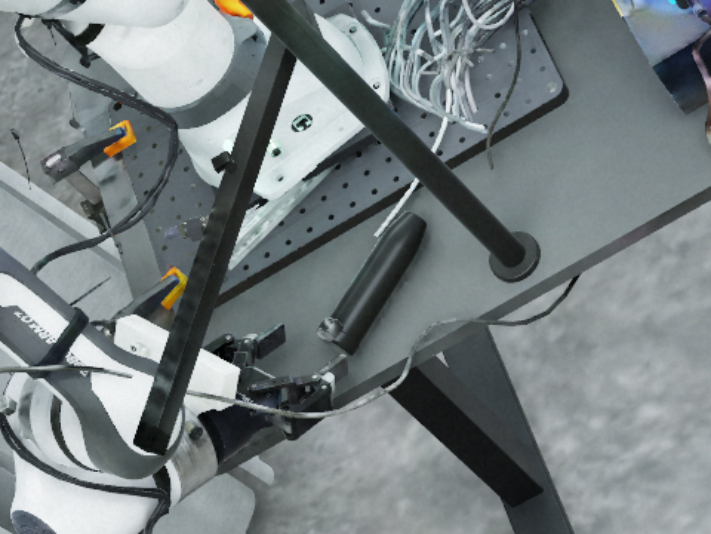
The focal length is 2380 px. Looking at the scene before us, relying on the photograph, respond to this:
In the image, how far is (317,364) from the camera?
90.75 inches

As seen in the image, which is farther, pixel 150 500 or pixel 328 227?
pixel 328 227

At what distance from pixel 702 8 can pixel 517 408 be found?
3.631 feet

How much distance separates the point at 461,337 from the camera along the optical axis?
2263mm

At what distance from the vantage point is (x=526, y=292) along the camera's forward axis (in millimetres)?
2237

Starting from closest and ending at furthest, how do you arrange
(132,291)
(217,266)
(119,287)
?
(217,266) < (132,291) < (119,287)

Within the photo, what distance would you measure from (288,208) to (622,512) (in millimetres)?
928

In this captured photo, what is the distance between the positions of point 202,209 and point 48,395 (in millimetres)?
475

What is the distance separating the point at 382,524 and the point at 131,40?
122.0 centimetres

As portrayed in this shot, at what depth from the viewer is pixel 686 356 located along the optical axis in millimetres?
3180

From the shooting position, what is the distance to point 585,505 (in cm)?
314.4

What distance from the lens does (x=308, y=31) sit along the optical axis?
1.913 metres

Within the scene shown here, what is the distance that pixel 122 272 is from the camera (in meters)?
3.152

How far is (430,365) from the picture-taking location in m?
2.841

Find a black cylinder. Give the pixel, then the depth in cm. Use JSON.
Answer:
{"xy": [385, 278], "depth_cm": 227.4}

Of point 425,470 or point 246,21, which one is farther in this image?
point 425,470

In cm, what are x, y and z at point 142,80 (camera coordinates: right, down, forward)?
(-20.1, -17.6, 224.7)

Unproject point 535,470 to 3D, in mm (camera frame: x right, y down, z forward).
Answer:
(234, 265, 3087)
